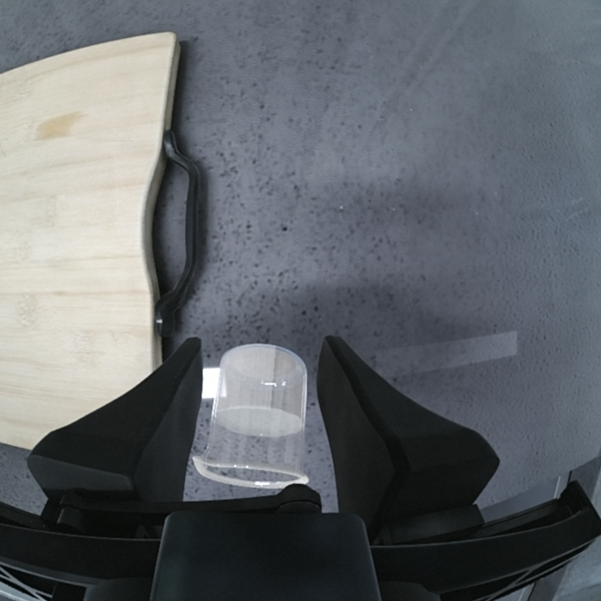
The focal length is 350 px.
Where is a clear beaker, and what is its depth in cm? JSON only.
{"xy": [256, 403], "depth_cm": 14.0}
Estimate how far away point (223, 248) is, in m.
0.20
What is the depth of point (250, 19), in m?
0.20
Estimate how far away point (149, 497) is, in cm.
5.8
